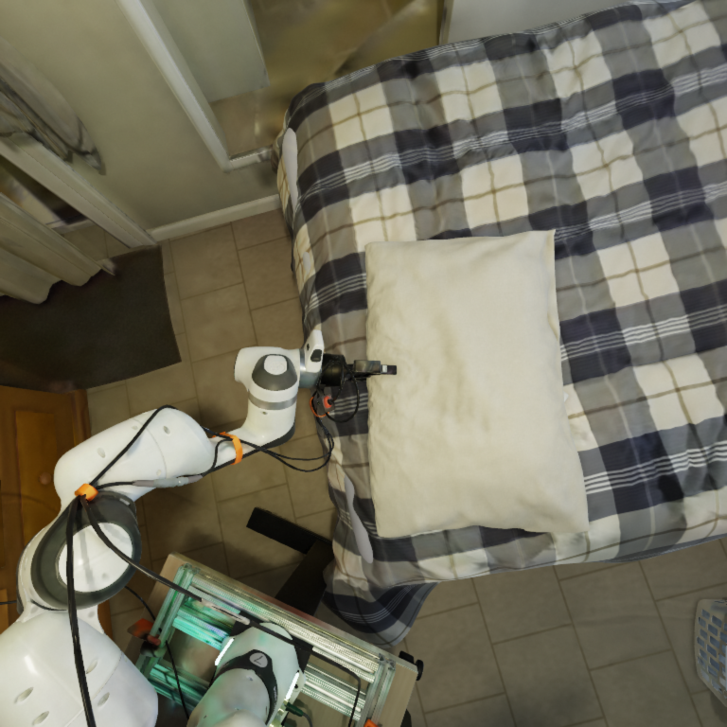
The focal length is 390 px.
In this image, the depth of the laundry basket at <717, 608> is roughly 1.34 meters.
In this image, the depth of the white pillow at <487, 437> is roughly 0.84 meters.
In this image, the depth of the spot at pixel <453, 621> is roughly 1.49 meters.
